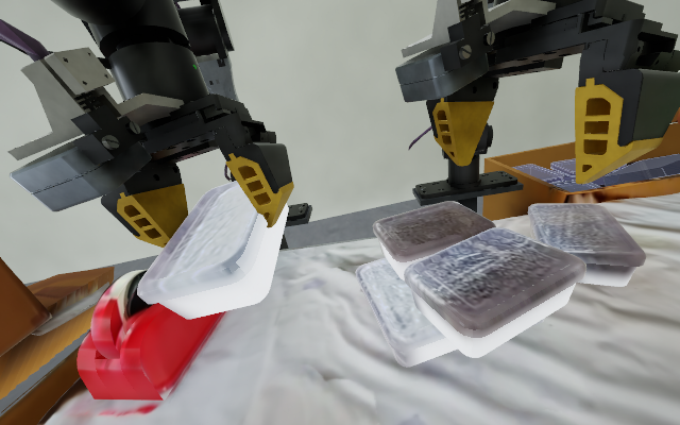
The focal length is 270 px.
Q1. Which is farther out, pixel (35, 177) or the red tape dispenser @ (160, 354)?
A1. Looking at pixel (35, 177) and the red tape dispenser @ (160, 354), the one further back is the red tape dispenser @ (160, 354).

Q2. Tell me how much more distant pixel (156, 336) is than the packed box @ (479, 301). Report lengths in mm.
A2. Behind the packed box @ (479, 301), at a greater camera distance, sits pixel (156, 336), by 80 mm.

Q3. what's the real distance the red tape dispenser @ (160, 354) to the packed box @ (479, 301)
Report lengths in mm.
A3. A straight line from the red tape dispenser @ (160, 354) to the packed box @ (479, 301) would be 326 mm long.

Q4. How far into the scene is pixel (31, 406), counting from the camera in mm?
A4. From where the picture was taken, pixel (31, 406) is about 482 mm away.

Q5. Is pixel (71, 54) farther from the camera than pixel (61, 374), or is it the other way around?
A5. Between pixel (71, 54) and pixel (61, 374), the greater distance from the camera belongs to pixel (61, 374).

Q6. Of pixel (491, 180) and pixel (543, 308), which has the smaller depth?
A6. Between pixel (491, 180) and pixel (543, 308), the one more in the foreground is pixel (543, 308).

